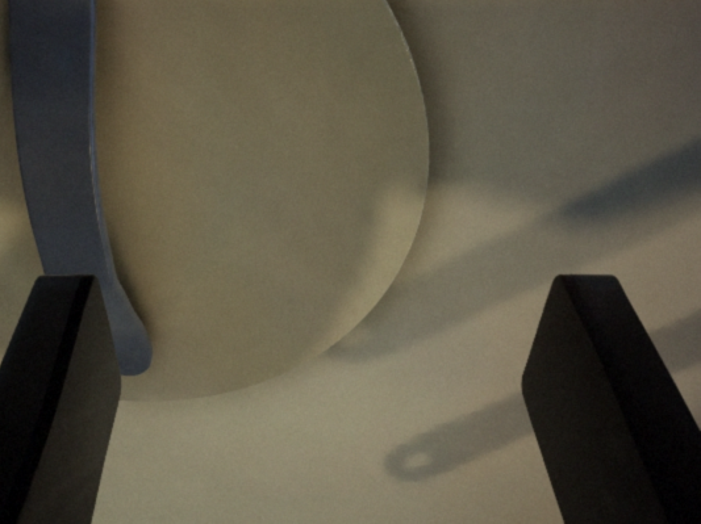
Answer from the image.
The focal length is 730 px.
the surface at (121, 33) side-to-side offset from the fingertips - Left 5 cm.
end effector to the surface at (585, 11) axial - 12 cm.
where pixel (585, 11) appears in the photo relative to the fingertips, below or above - Above.
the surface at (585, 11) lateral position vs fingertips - Right 8 cm.
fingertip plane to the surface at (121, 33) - 12 cm.
